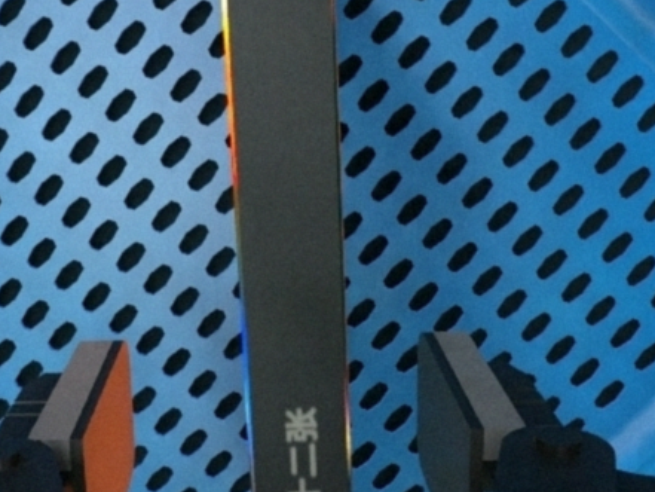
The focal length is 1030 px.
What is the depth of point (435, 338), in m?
0.15
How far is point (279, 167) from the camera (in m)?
0.12
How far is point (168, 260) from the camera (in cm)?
21.8
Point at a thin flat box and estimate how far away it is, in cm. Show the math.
Location: (274, 290)
Edges: (234, 226), (342, 222)
Span in pixels = √((342 - 234)² + (226 - 222)²) = 108 px
Real span ≈ 1.2 cm
Distance = focal length · real span / span in pixels = 1030 · 1.2 / 108 = 11.4 cm
